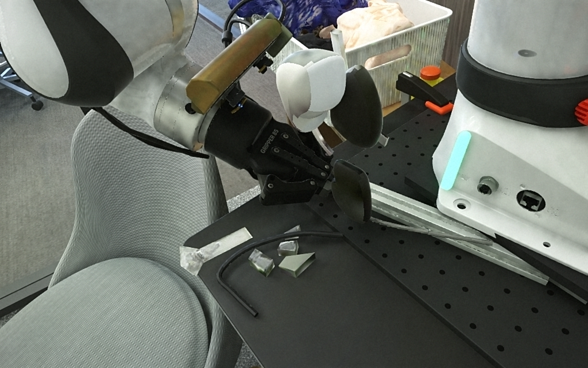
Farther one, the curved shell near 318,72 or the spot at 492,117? spot at 492,117
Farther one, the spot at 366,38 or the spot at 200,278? spot at 366,38
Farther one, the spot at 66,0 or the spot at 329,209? spot at 329,209
